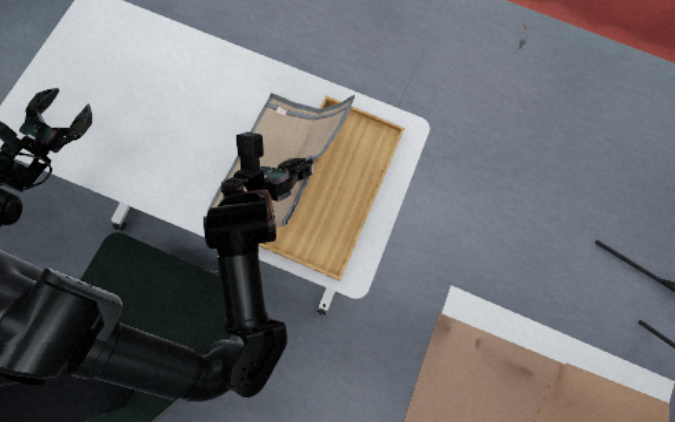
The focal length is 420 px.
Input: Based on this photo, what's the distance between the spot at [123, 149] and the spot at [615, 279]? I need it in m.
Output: Approx. 2.18 m
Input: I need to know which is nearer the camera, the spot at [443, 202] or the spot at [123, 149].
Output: The spot at [123, 149]
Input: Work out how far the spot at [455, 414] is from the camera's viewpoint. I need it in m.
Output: Approx. 1.77 m
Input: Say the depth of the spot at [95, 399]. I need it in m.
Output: Approx. 1.16 m
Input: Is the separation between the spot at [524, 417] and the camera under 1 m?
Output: Nope
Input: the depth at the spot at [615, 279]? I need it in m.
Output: Approx. 2.02 m
